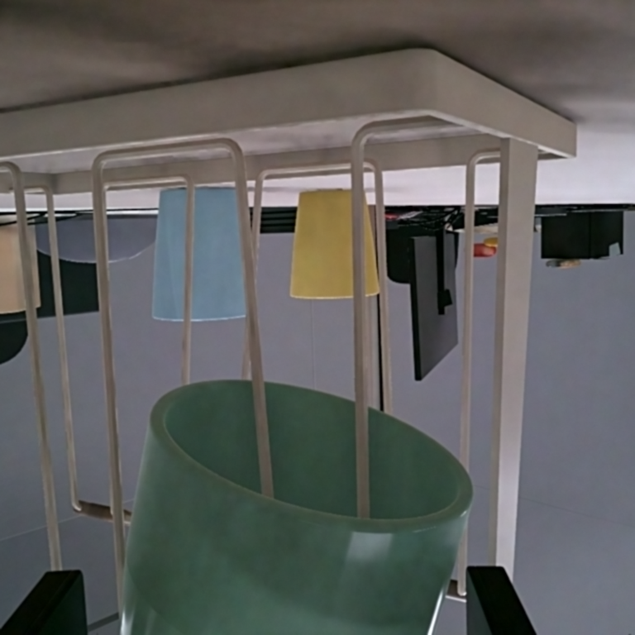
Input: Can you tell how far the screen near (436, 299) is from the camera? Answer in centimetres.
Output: Around 188.1 cm
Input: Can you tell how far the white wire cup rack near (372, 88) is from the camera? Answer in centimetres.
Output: Around 12.1 cm
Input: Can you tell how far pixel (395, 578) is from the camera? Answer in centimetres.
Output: Around 12.4 cm
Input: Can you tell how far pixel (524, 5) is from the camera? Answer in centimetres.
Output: Around 9.9 cm
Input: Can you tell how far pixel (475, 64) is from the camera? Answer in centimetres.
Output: Around 13.5 cm
